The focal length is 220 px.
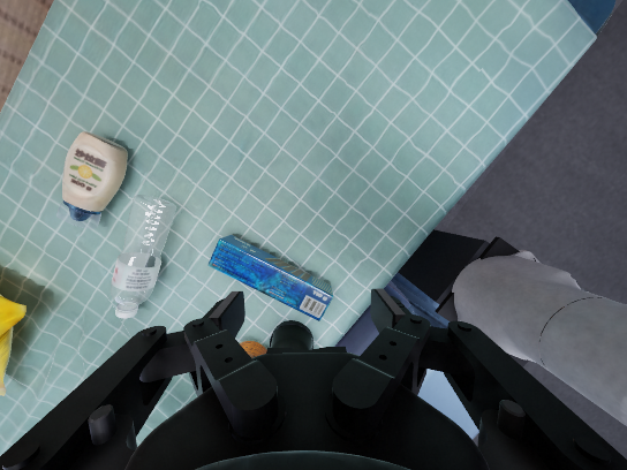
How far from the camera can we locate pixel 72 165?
1.055 ft

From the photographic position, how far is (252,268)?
1.126 ft

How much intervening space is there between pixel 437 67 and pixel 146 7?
0.463 metres

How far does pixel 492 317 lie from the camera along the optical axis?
331 mm

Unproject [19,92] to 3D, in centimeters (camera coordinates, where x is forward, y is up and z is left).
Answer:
(34.6, 23.4, 48.8)

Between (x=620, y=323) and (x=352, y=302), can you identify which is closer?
(x=620, y=323)

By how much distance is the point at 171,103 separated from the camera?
0.354m

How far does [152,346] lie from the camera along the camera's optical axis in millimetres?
83

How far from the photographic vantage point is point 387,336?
8.1cm

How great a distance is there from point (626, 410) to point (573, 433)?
10.98 inches

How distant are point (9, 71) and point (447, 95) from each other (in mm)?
850

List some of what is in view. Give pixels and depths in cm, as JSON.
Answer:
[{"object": "beige salad dressing bottle", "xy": [95, 154], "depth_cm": 32.2}, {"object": "clear plastic water bottle", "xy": [130, 272], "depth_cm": 33.3}, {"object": "blue box", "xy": [319, 294], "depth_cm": 35.0}]

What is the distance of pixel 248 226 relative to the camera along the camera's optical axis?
0.384 m

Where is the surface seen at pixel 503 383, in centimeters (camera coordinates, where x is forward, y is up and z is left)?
(6.6, -4.5, -5.7)

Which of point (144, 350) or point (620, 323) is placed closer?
point (144, 350)

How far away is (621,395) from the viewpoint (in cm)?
19.7

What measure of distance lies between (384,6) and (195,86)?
0.319 metres

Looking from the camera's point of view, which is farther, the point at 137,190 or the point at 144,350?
the point at 137,190
